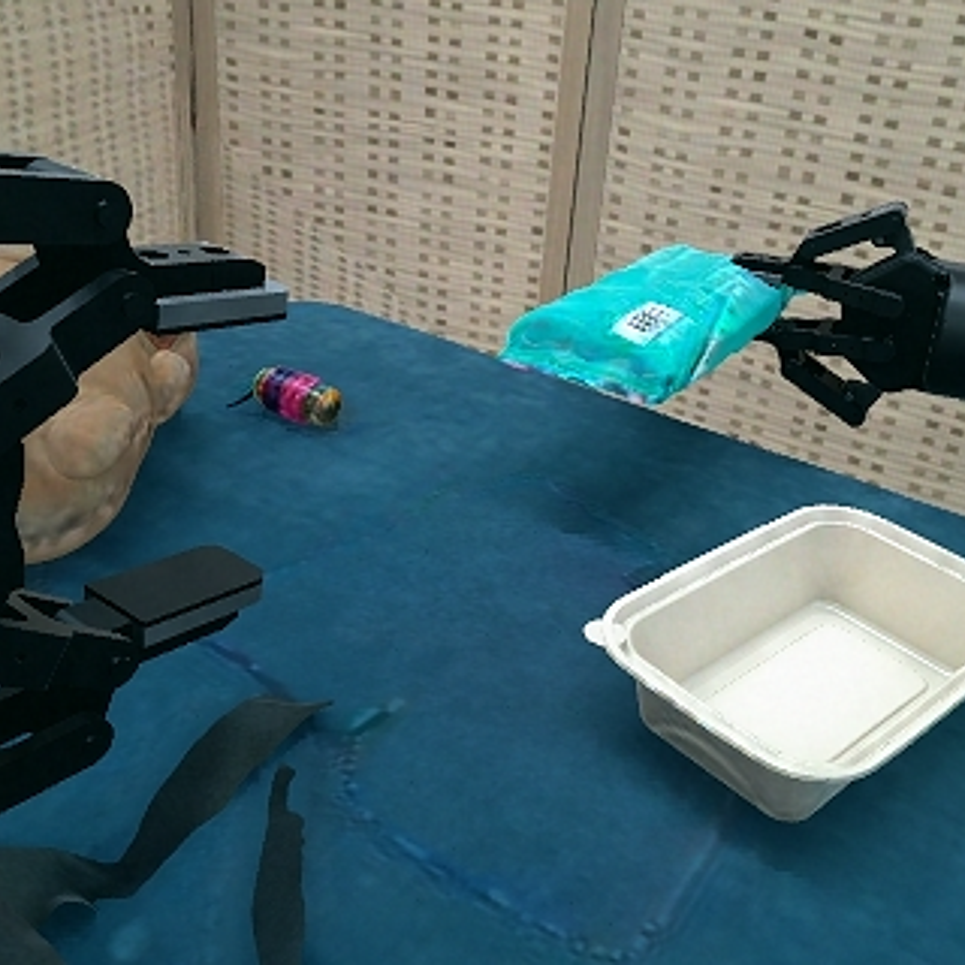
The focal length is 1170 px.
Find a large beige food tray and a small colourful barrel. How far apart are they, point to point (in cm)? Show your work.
Large beige food tray: at (767, 622), depth: about 55.7 cm
Small colourful barrel: at (318, 399), depth: about 68.3 cm
Gap in the image plane: about 26.6 cm
Depth gap = 68.3 - 55.7 = 12.6 cm
Straight-line distance = sqrt(gap in the image plane^2 + depth gap^2) = sqrt(26.6^2 + 12.6^2) = 29.4 cm
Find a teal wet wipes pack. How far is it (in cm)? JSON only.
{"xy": [692, 294], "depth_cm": 63.2}
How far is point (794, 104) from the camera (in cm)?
103.6
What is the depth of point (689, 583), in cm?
51.5
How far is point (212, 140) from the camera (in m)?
1.26
